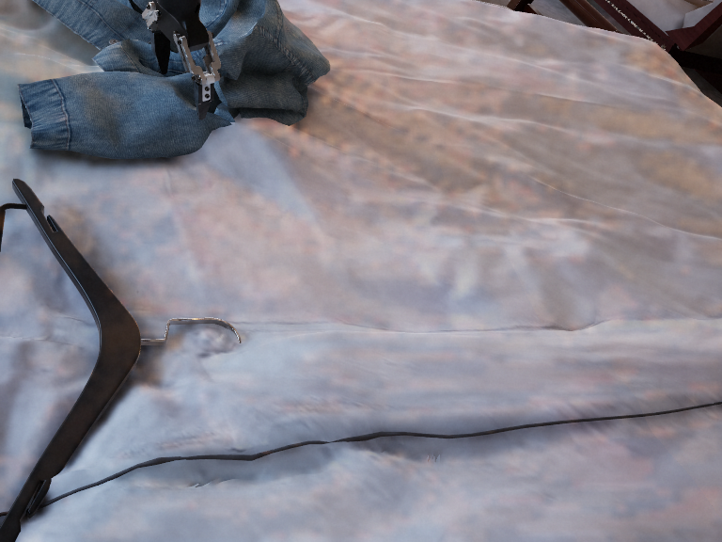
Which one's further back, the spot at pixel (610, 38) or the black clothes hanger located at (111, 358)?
The spot at pixel (610, 38).
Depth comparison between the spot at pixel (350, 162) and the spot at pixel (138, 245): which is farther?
The spot at pixel (350, 162).
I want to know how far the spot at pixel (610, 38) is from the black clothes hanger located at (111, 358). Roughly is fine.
~63 in.
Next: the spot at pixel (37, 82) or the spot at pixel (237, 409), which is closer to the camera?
The spot at pixel (237, 409).
